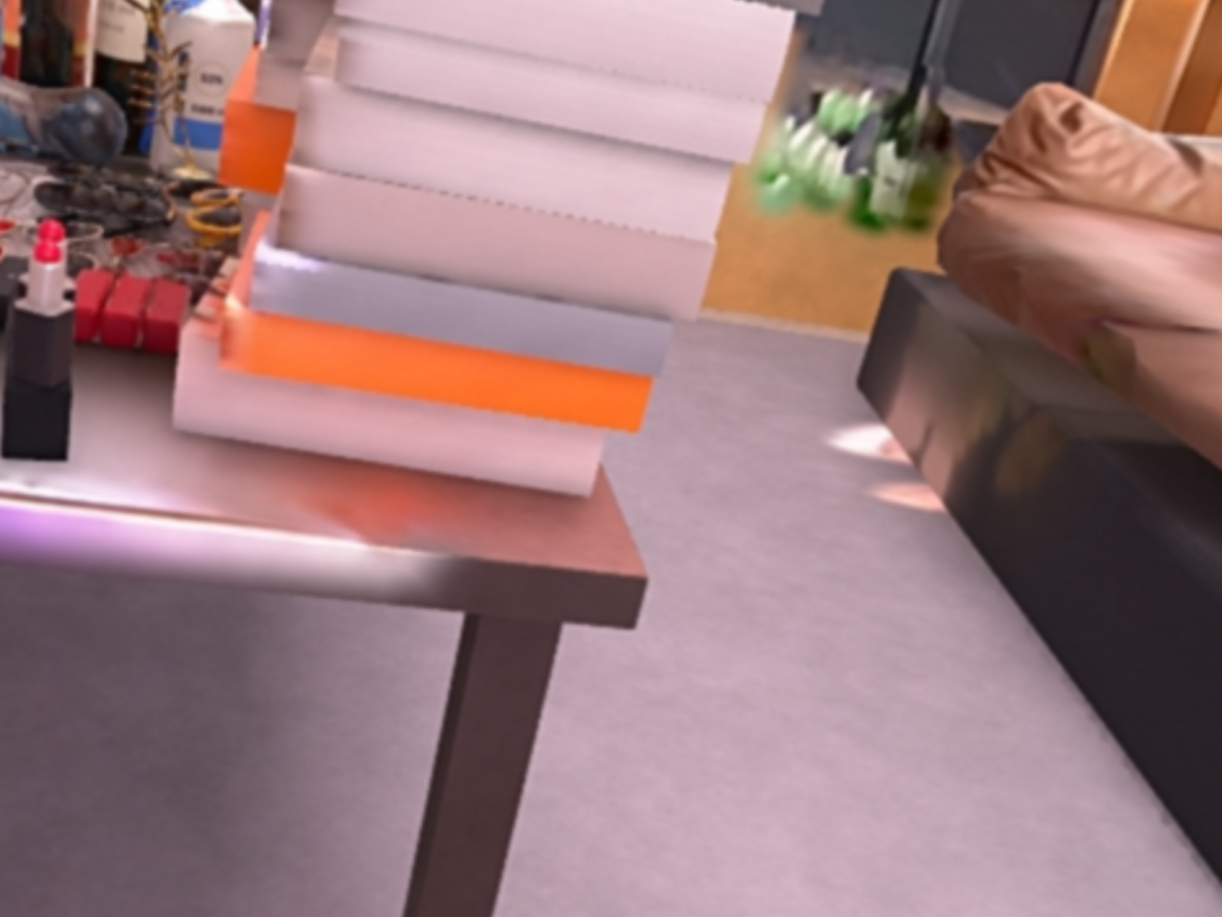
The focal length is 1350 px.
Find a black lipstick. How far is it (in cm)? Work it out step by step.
Pixel: (37, 343)
Edges: (40, 385), (47, 240)
Apparent size = sqrt((47 - 40)^2 + (385 - 240)^2) = 145 px
True size ≈ 6.7 cm
Distance = focal length * true size / apparent size = 1350 * 6.7 / 145 = 62.4 cm
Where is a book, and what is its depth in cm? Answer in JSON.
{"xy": [588, 6], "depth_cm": 57.5}
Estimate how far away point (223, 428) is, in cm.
70.6
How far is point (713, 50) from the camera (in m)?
0.587
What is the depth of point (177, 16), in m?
1.115
